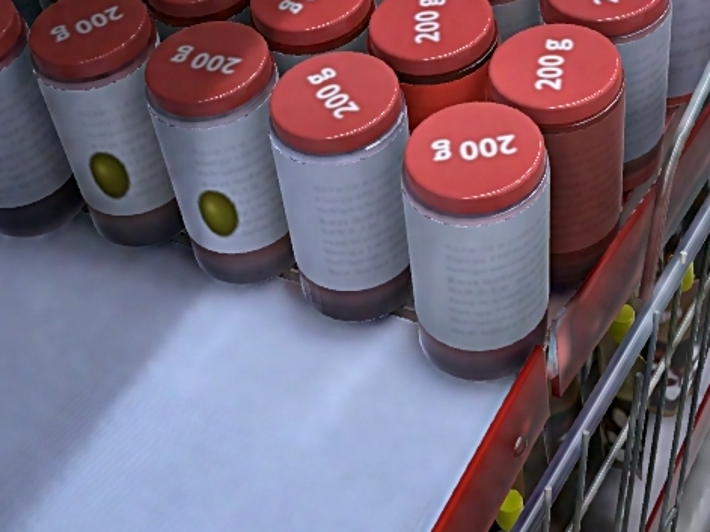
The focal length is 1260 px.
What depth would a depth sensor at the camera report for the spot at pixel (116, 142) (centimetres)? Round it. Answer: 55 centimeters.
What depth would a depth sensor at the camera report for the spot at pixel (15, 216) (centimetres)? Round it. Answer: 61 centimeters.
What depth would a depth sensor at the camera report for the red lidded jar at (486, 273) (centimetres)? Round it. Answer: 47 centimeters.
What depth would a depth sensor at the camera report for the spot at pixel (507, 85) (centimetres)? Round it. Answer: 49 centimeters.
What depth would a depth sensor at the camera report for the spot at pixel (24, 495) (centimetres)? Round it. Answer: 52 centimeters.
